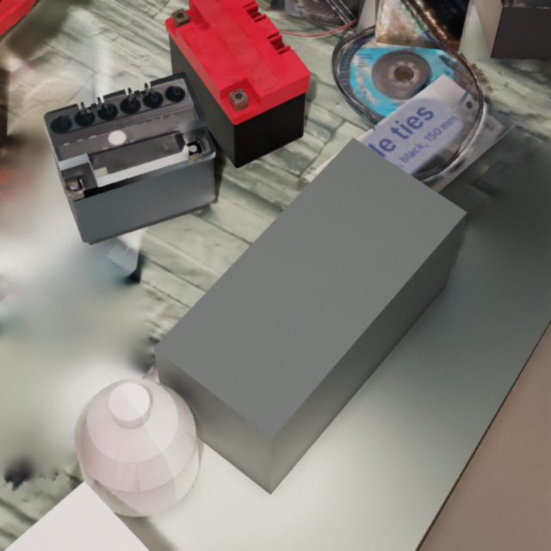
**Question:** How long would a straight line from the dark grey battery @ (x=154, y=152) to the large grey box @ (x=369, y=236) be, in centimeters?
**Answer:** 17.2 cm

**Question:** So is point (x=433, y=290) further from the camera than 140 cm, would you say? (yes/no)
**Answer:** no

**Question:** Compare the translucent plastic bottle @ (x=150, y=472) with the red battery @ (x=241, y=121): which one is closer to the camera?
**Answer:** the translucent plastic bottle

**Question:** Estimate the camera's range to the large grey box @ (x=369, y=236). I need it in centimeters.
**Answer:** 84.5 cm

**Question:** Taking 60 cm as the threshold, is the dark grey battery @ (x=154, y=152) beyond it from the camera? (yes/no)
**Answer:** yes

**Question:** What depth would a depth sensor at the camera report for point (x=205, y=388), in centimeters?
**Answer:** 79.1 cm

